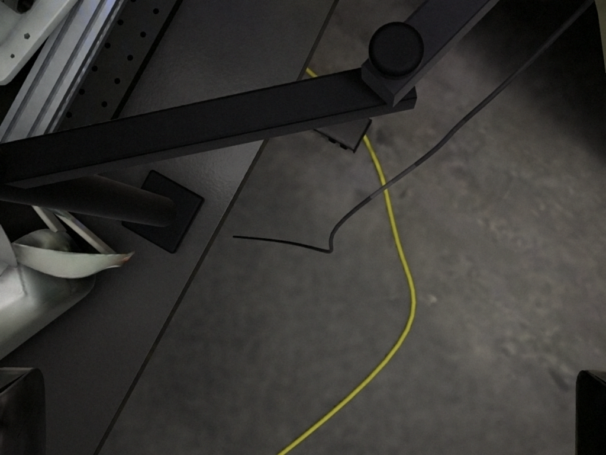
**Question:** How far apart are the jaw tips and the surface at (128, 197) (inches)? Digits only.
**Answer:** 16.2

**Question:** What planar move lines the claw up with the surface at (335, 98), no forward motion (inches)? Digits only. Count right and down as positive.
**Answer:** +0.6, -3.3

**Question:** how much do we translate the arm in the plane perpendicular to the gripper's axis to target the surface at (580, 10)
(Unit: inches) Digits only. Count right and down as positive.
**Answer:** +7.6, -6.6

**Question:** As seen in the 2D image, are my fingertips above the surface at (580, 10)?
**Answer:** no

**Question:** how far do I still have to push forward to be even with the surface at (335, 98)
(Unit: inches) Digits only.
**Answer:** 8.0

